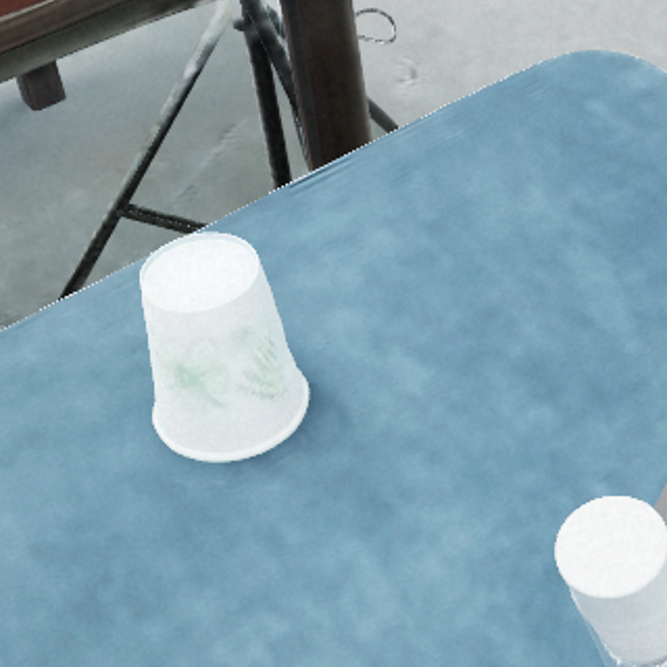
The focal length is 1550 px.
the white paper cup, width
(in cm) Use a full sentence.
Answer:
To fit around the white paper cup, the fingers should spread 6.1 cm.
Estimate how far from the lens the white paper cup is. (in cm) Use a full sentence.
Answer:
From the viewpoint of this photo, the white paper cup is 69.6 cm away.
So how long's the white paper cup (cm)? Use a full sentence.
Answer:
Lengthwise, the white paper cup comes in at around 10.4 cm.
